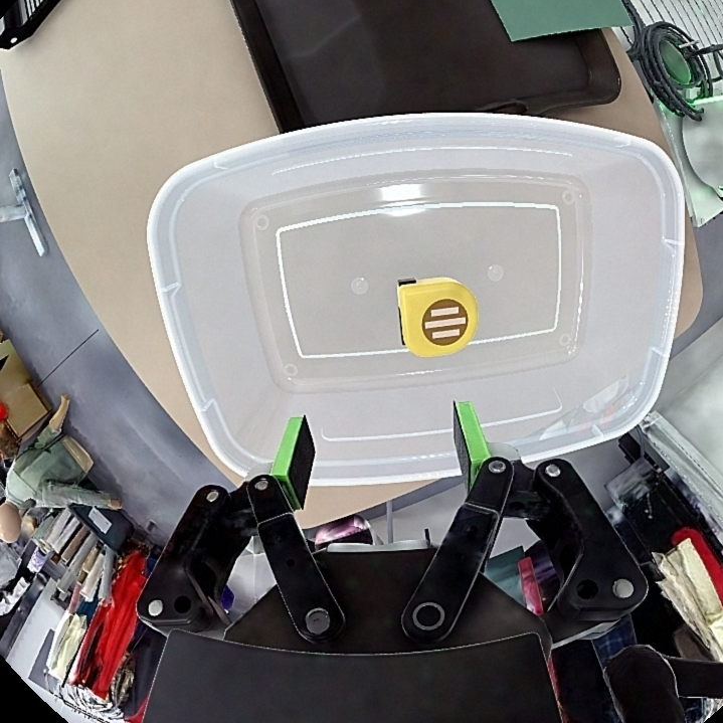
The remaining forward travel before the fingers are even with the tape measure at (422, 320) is 10.2 centimeters.
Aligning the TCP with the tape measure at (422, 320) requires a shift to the right.
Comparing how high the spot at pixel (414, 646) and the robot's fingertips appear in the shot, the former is lower.
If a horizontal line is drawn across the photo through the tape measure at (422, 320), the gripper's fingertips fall below it.
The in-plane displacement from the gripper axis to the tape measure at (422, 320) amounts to 3.0 centimeters right and 1.0 centimeters up.
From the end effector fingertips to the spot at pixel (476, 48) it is 28.0 centimeters.
